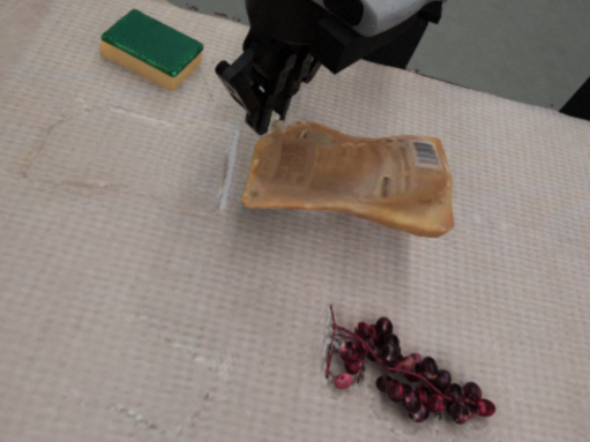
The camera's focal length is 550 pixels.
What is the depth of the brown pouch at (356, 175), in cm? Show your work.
Physical size ≈ 18.6 cm
Edges: (253, 158), (452, 191)
Size in the image = √((452 - 253)² + (191 - 158)²) = 202 px
Depth = focal length · physical size / size in the image = 550 · 18.6 / 202 = 50.6 cm
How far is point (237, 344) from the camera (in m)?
0.50
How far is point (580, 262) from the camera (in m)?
0.67
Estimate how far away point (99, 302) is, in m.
0.49
